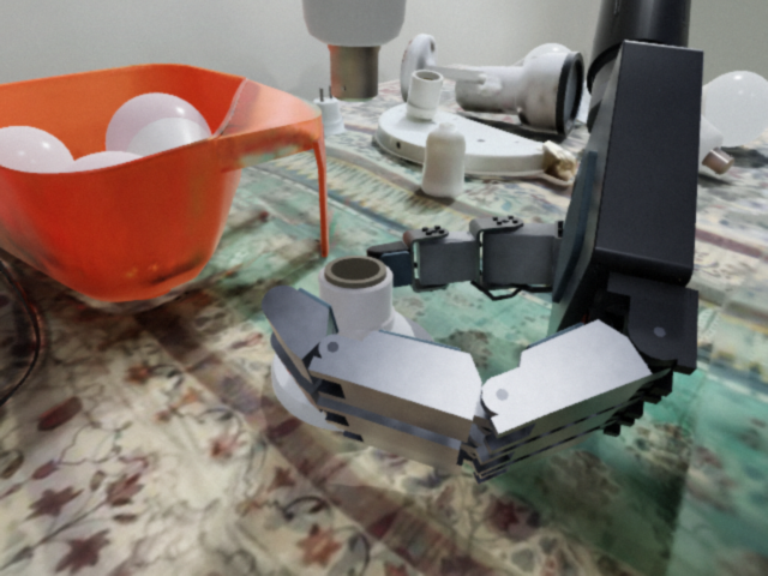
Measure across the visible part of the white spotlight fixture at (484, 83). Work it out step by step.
Actual size ≈ 25.0 cm
Endpoints: (399, 73), (583, 95)
Apparent size = √((583 − 399)² + (95 − 73)²) = 185 px
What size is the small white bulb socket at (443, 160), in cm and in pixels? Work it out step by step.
Actual size ≈ 7.1 cm
Endpoints: (441, 196), (447, 122)
Apparent size = √((447 − 441)² + (196 − 122)²) = 74 px
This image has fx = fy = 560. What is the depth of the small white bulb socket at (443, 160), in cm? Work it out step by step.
Depth = focal length × actual size ÷ apparent size = 560 × 7.1 ÷ 74 = 53.7 cm
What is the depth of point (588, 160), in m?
0.249
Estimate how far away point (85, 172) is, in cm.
27.1
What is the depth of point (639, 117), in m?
0.227
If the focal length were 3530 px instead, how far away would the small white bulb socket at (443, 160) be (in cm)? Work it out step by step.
Depth = focal length × actual size ÷ apparent size = 3530 × 7.1 ÷ 74 = 338.7 cm
